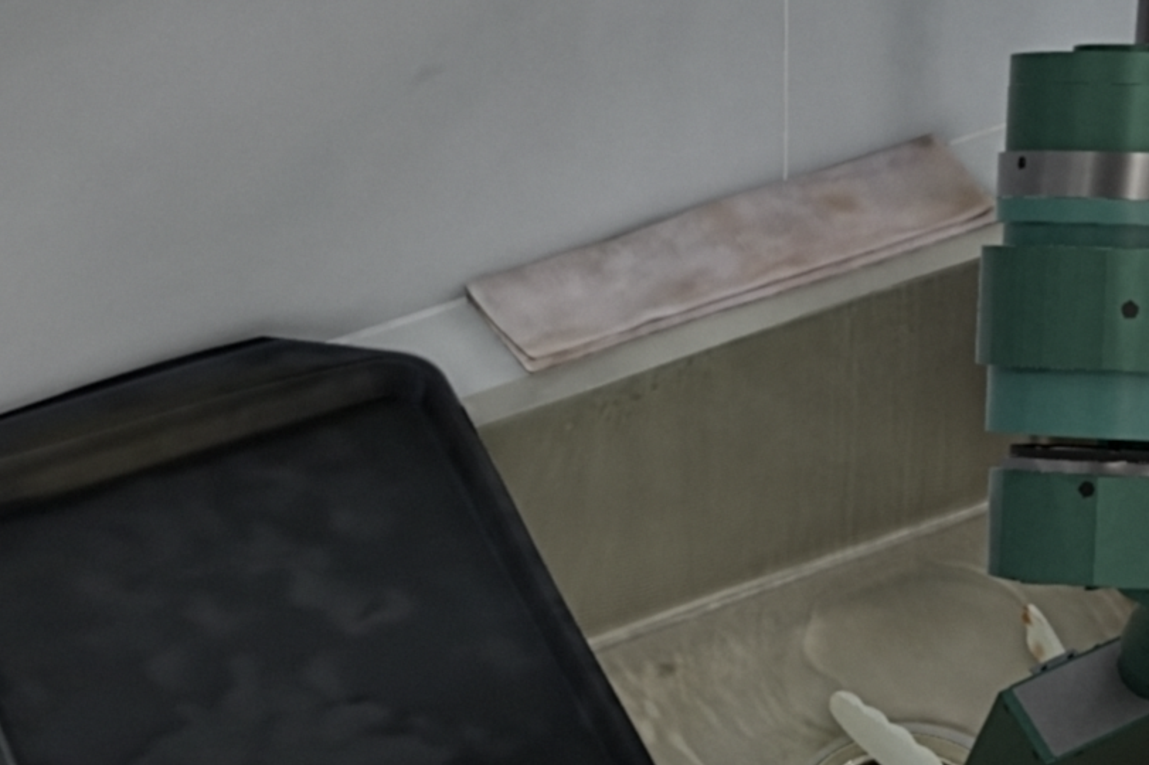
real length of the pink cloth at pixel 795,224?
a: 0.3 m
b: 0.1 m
a: 0.3 m

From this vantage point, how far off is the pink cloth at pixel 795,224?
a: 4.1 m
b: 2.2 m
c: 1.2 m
b: 2.2 m

